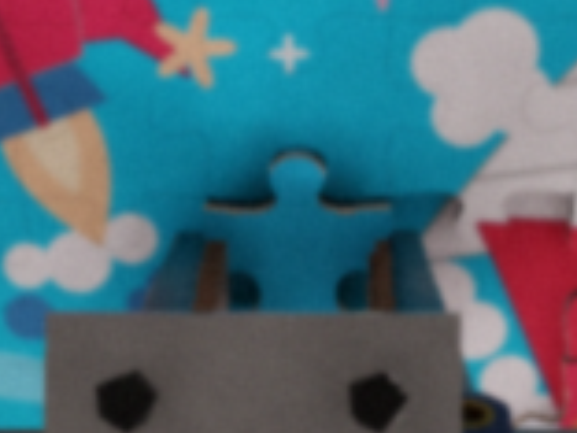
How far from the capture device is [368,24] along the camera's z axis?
0.212 metres

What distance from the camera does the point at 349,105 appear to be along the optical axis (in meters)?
0.216

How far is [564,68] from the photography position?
0.700 feet

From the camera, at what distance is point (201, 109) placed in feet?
0.713

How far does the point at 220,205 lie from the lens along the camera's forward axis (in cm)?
22.5

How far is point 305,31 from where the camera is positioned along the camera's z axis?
0.697ft

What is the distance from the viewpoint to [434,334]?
3.83 inches

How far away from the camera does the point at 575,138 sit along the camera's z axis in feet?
0.714
